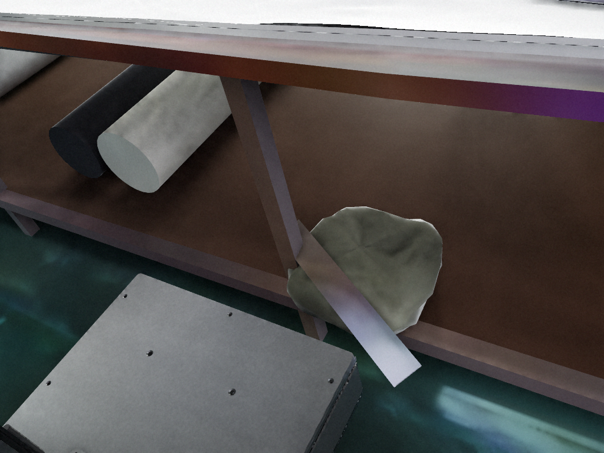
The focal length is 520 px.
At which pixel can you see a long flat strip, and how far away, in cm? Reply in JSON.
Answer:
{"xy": [357, 322], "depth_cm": 98.6}

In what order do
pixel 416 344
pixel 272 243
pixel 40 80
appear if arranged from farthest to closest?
1. pixel 40 80
2. pixel 272 243
3. pixel 416 344

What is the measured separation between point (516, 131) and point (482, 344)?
70.4 centimetres

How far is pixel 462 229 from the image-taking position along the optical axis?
124.8 centimetres

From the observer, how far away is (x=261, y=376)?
34.33 inches

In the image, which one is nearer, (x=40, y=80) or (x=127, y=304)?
(x=127, y=304)

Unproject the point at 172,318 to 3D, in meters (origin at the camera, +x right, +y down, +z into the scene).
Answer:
(-0.246, 0.175, 0.994)

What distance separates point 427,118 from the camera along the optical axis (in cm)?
158.3

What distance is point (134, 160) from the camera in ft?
4.890

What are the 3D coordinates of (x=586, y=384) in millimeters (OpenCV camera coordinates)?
(511, 283, 938)

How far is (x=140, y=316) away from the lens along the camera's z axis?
3.325 ft

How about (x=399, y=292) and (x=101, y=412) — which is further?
(x=399, y=292)

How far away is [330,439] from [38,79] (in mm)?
2173

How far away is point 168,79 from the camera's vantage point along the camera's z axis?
1.611m

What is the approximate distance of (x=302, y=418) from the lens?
0.807m

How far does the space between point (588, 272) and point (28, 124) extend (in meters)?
1.990

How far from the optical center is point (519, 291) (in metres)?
1.100

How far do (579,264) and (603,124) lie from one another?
0.512 m
